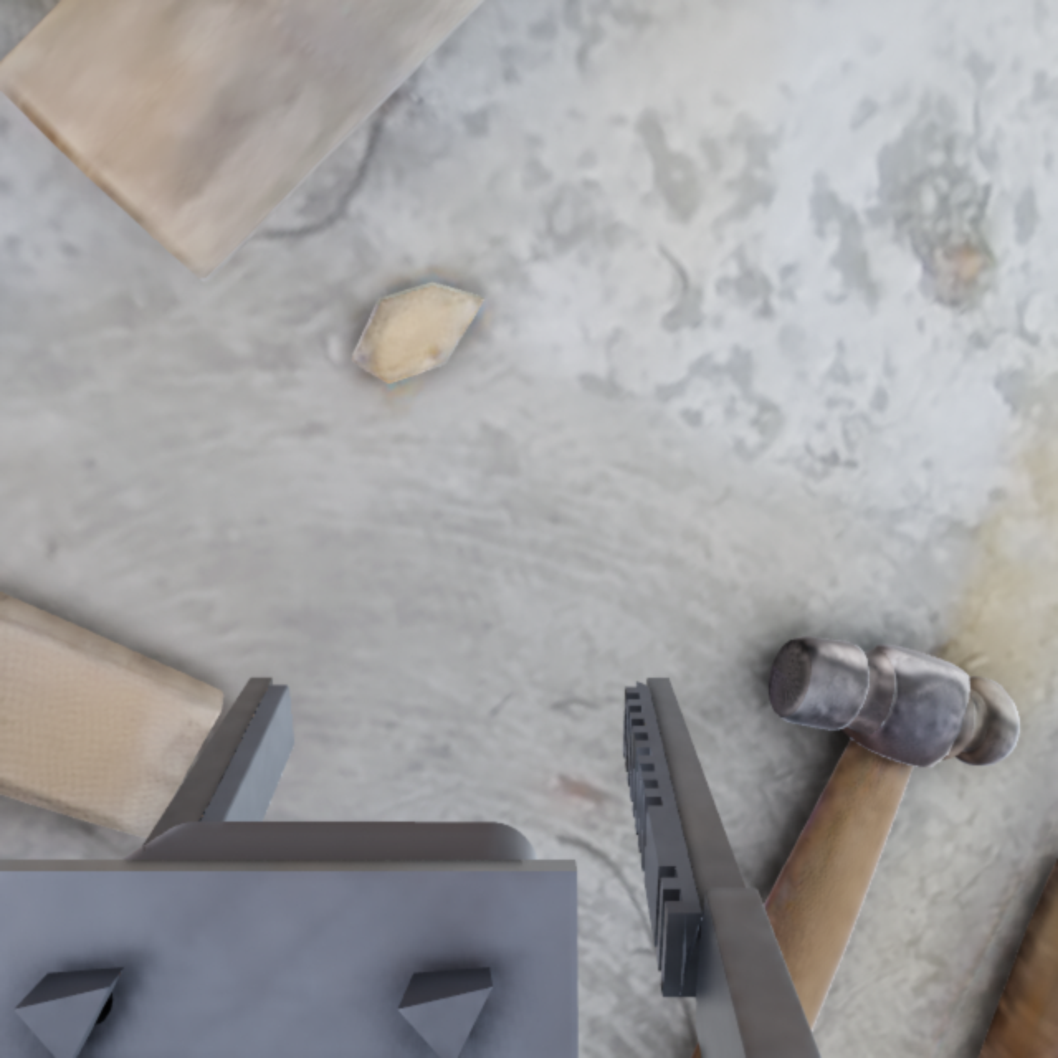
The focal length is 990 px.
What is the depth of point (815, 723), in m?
0.285
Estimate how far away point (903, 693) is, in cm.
28.8
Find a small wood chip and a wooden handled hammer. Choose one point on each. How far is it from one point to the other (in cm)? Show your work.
Small wood chip: at (422, 334), depth ≈ 25.0 cm
Wooden handled hammer: at (880, 719), depth ≈ 28.8 cm
Gap across the image ≈ 16.6 cm
Depth gap = 28.8 − 25.0 = 3.8 cm
Distance = √(gap across the image² + depth gap²) = √(16.6² + 3.8²) = 17.0 cm
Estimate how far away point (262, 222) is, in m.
0.237
